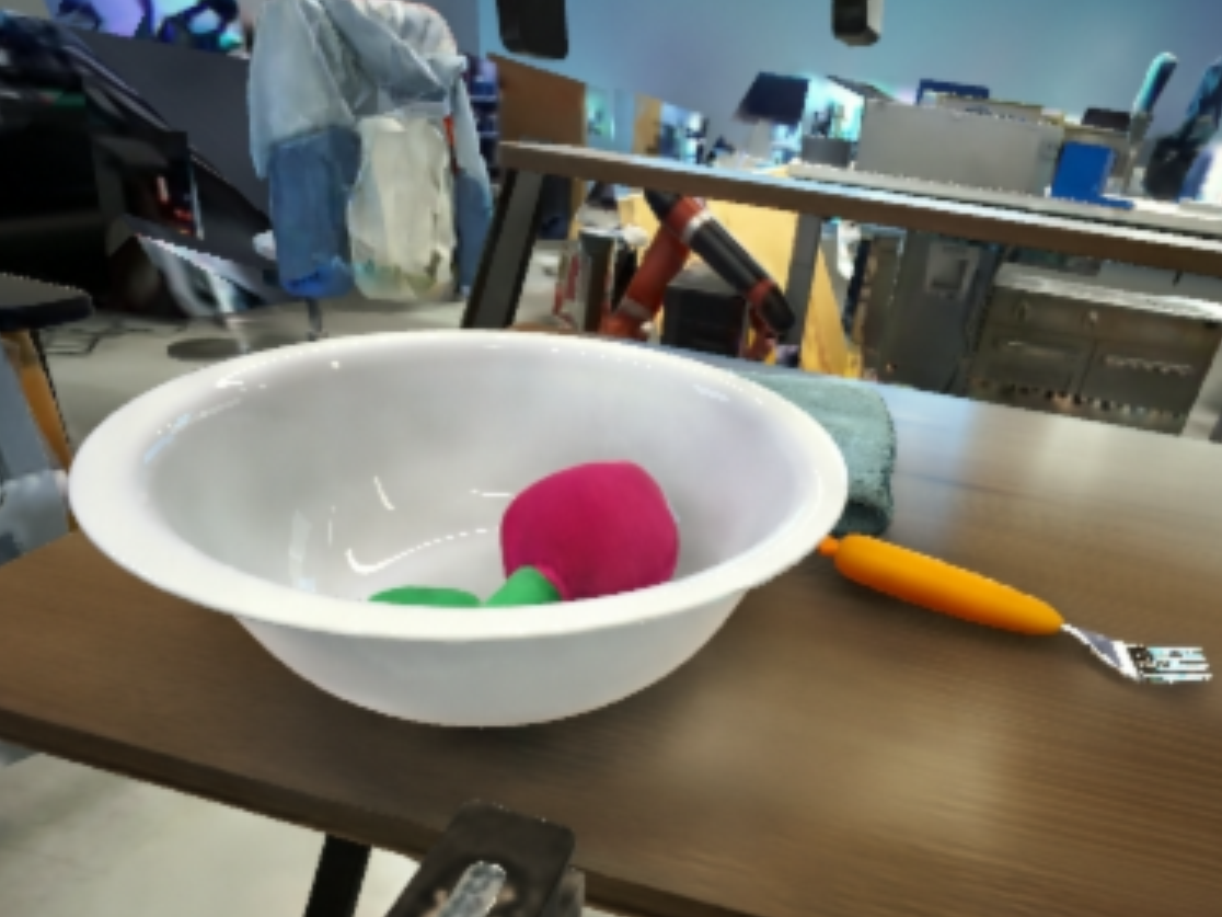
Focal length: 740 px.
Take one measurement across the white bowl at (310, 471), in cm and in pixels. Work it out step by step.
Physical size ≈ 16.7 cm
Edge pixels: (82, 527), (833, 527)
Size in pixels = 833 - 82 = 751 px
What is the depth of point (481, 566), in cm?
27.2
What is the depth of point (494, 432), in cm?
30.8
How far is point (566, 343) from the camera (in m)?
0.31
